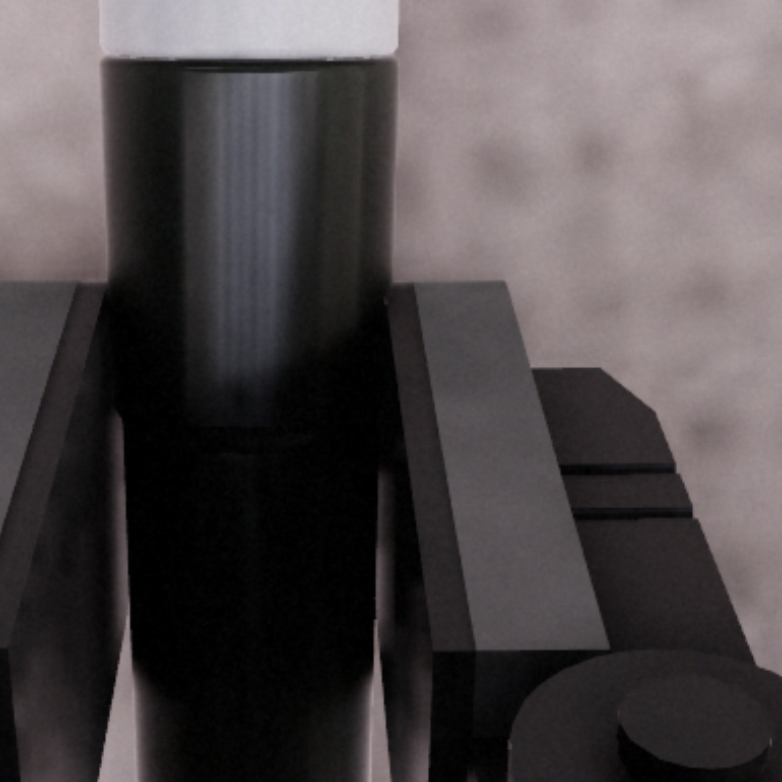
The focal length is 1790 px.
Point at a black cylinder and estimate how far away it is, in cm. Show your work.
Pixel: (256, 685)
Edges: (124, 461), (379, 461)
Span in pixels = 379 − 124 = 255 px
Real span ≈ 1.4 cm
Depth = focal length × real span ÷ span in pixels = 1790 × 1.4 ÷ 255 = 9.8 cm
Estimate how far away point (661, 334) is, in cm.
13.8
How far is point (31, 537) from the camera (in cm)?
7.4
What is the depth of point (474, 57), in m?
0.13
